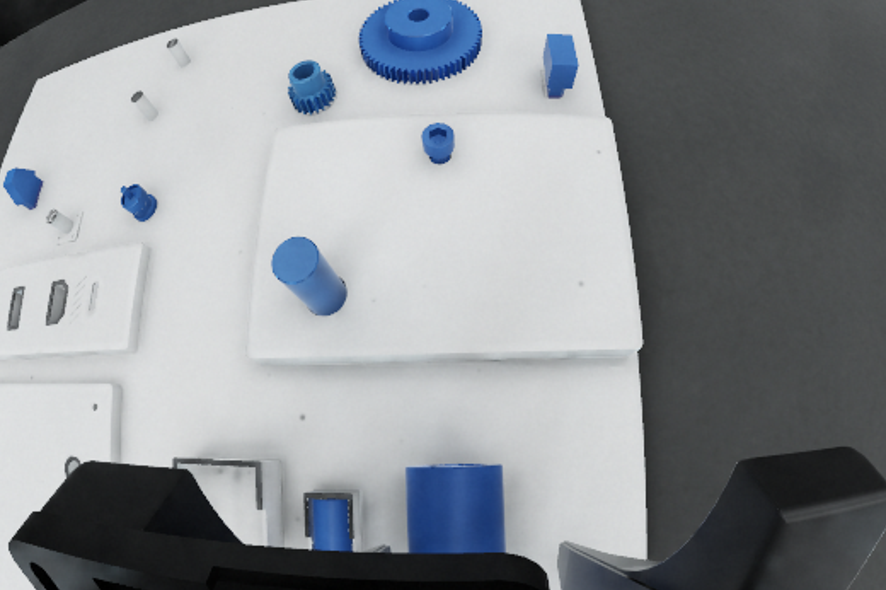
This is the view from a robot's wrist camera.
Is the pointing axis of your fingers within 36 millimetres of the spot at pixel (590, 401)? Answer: No.
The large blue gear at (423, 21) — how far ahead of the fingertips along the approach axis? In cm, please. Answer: Roughly 14.5 centimetres ahead of the tips.
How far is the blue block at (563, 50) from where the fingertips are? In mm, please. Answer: 208 millimetres, roughly.
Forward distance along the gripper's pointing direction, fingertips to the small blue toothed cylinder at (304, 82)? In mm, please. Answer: About 122 millimetres, forward only.
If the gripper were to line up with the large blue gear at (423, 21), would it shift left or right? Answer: For the large blue gear at (423, 21), it's left.
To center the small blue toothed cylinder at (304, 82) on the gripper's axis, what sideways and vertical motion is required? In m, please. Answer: The gripper should go 0.076 metres left and 0.150 metres up.
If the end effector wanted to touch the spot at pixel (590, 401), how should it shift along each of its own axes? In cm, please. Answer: In the end effector's own frame, reaching the spot at pixel (590, 401) takes a move of 4.5 centimetres right, 2.6 centimetres up and 5.3 centimetres forward.
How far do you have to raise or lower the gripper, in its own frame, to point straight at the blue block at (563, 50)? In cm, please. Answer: The up/down offset of the blue block at (563, 50) from the tool axis, in the gripper's frame, is 16.1 centimetres up.
